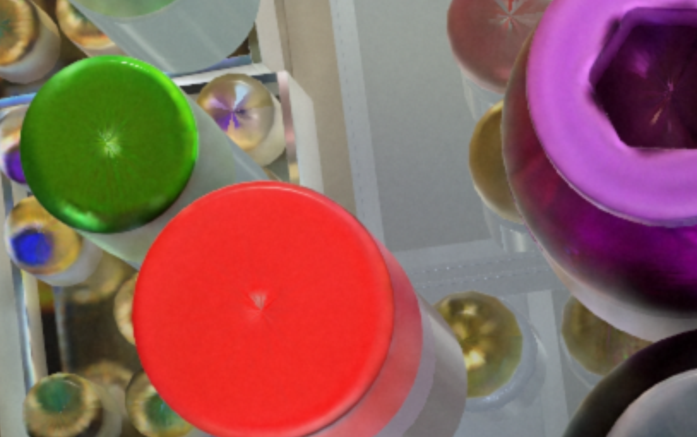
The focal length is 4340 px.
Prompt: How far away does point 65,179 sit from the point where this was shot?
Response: approximately 0.611 m

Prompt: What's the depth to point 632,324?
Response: approximately 0.662 m

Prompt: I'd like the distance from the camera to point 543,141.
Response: approximately 0.584 m

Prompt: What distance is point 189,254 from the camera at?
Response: approximately 0.576 m

